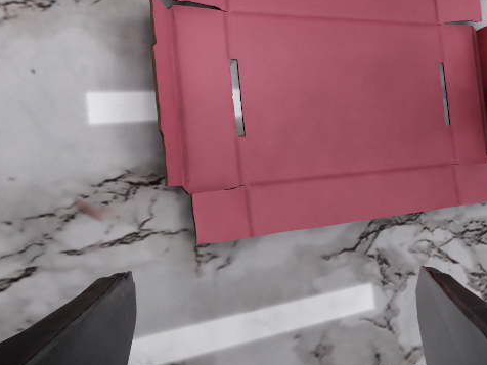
1. What's the sideways correction so the jaws line up with the spot at x=159, y=48? A rough figure will do. Reply in plain English.
Maybe 5 cm left.
2. Does the unfolded pink box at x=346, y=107 lie left or right of the jaws? Reply in plain English.
Right, no doubt.
3. Distance, please: fingertips to the spot at x=119, y=93. A rough figure will do. Reply in plain English.
14 cm, roughly.
4. how far is the unfolded pink box in front of gripper along the direction its pointing
A rough figure will do. Reply in plain English.
About 14 cm along the axis.
